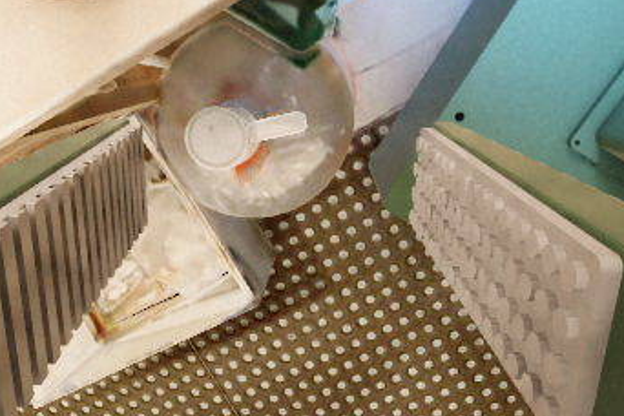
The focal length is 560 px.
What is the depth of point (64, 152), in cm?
8.6
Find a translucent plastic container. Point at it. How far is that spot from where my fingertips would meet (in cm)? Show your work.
Where the fingertips would meet: pixel (278, 173), depth ≈ 12.0 cm
Translucent plastic container: pixel (230, 101), depth ≈ 62.6 cm
Ahead = object depth - fingertip depth = 62.6 - 12.0 = 50.6 cm
Right of the fingertips ≈ -3.6 cm
Down from the fingertips ≈ -10.3 cm
Total distance = √(ahead² + right² + down²) = √(50.6² + (-3.6)² + (-10.3)²) = 51.8 cm
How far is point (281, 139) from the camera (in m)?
0.65
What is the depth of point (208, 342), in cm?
115.5
